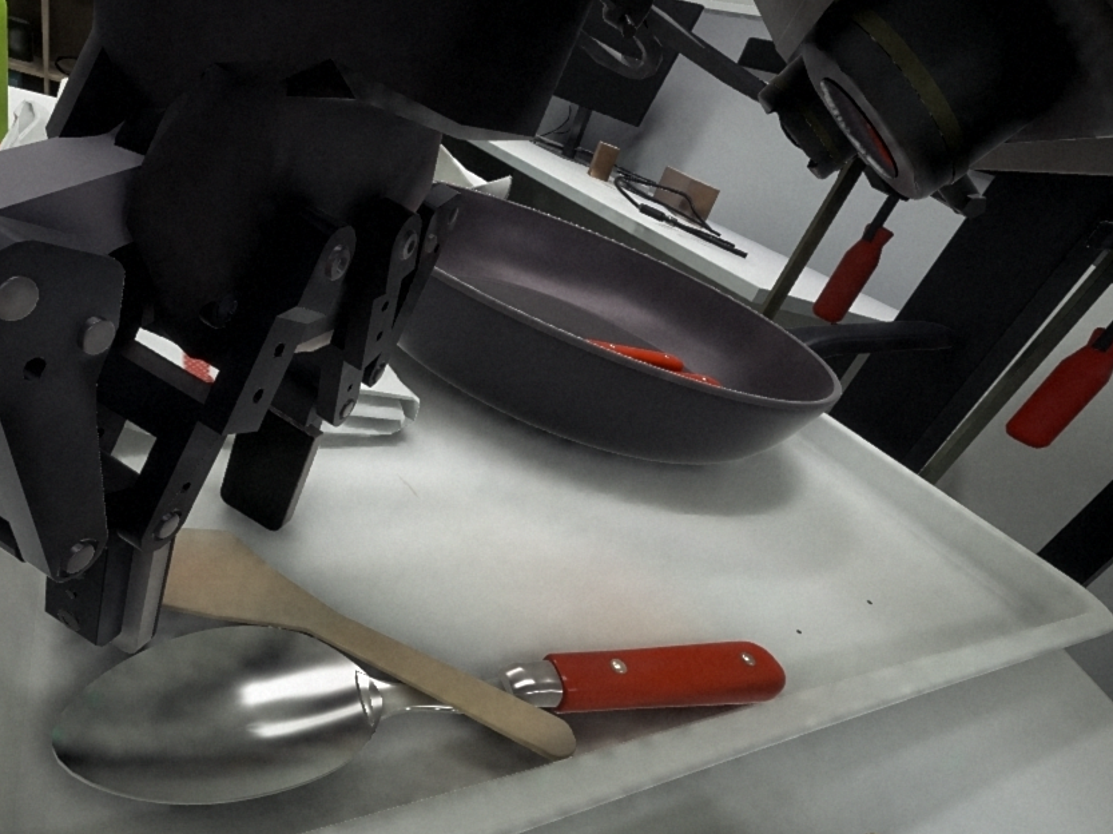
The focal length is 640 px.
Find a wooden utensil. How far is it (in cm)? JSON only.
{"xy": [254, 590], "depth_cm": 16.2}
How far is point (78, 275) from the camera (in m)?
0.07
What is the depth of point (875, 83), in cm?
5.3
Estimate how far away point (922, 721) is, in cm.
22.7
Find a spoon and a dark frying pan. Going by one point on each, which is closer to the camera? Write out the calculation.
Spoon: at (210, 713), depth ~ 13.3 cm
Dark frying pan: at (527, 298), depth ~ 48.6 cm
Compare the depths: 13.3 < 48.6
Closer to the camera: spoon
